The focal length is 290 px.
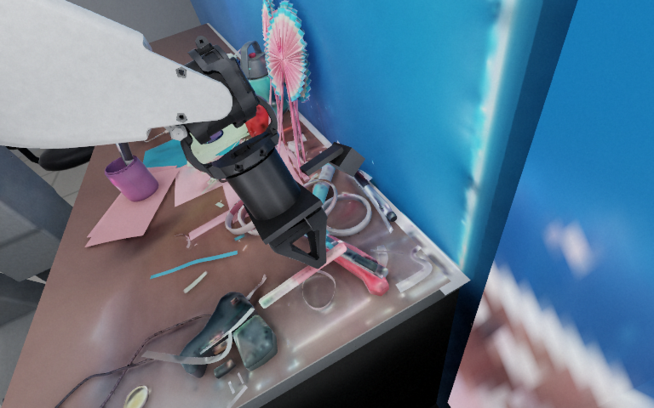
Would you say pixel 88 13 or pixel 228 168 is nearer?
pixel 88 13

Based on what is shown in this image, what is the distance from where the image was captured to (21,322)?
2.814 feet

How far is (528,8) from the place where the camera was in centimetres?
16.8

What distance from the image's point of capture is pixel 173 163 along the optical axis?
74.5 cm

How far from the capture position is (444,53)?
0.24 metres

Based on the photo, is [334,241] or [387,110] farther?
[334,241]

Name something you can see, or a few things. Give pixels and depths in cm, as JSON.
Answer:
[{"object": "white tape roll", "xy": [229, 219], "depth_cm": 53.2}, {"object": "pink paper sheet", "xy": [134, 222], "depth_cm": 59.5}, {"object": "purple small pot", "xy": [131, 182], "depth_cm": 60.9}, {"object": "dark glue gun", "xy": [255, 339], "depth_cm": 34.6}, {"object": "paper fan", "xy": [290, 49], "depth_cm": 48.9}]

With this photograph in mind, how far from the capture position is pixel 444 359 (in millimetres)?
598

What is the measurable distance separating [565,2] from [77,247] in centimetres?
78.6

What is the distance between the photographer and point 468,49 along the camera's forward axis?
8.53 inches

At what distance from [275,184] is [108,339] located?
371 millimetres

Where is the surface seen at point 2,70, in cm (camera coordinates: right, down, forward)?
(-18.1, -7.5, 16.2)

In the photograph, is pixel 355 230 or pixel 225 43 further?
pixel 225 43

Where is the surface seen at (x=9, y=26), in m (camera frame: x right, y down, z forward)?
(-0.172, -0.096, 0.158)

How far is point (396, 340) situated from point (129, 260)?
0.48 m

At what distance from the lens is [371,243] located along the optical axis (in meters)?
0.44

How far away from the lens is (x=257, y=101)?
0.25m

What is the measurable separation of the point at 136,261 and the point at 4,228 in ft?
1.41
